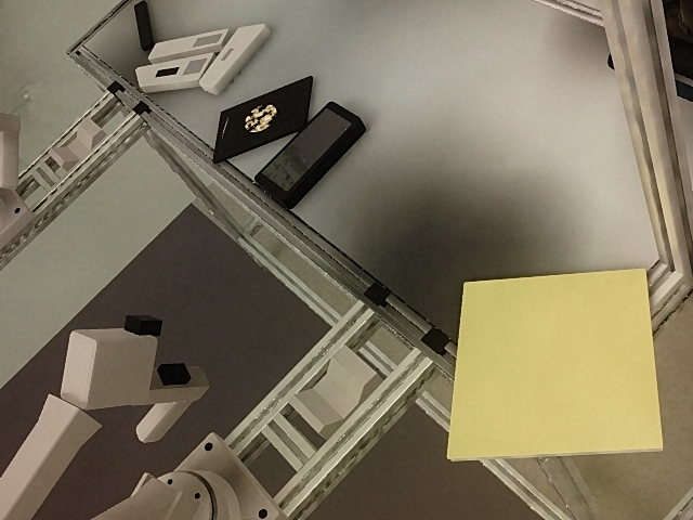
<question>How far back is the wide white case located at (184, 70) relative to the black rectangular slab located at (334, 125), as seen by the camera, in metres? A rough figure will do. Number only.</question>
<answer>0.23</answer>
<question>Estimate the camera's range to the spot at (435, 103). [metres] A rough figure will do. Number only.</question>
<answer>1.10</answer>
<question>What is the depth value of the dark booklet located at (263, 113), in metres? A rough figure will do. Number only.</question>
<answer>1.23</answer>
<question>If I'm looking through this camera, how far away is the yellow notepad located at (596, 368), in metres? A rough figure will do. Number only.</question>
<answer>0.81</answer>
